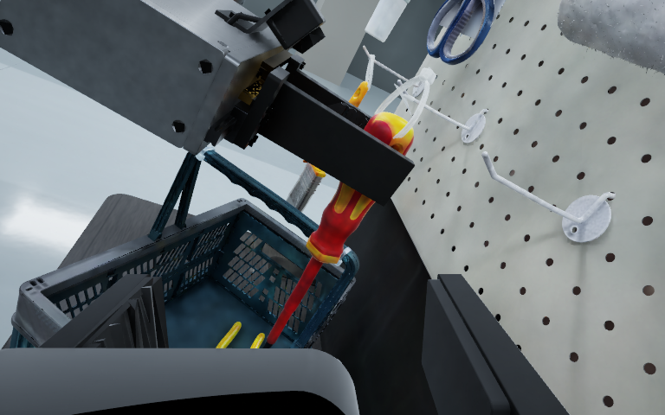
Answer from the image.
Q1. The blue scissors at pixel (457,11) are the target. How far do I shift sideways and vertically to align, in centimetres?
A1. right: 12 cm; up: 13 cm

Q2. To point the jaws dead-on at the spot at pixel (109,29), how much should they move horizontally and vertically in the tool frame, in centimetres?
A2. left: 7 cm; up: 8 cm

Q3. Which one's nearer to the gripper jaws — the spot at pixel (561,87) or the spot at pixel (267,191)?
A3. the spot at pixel (267,191)

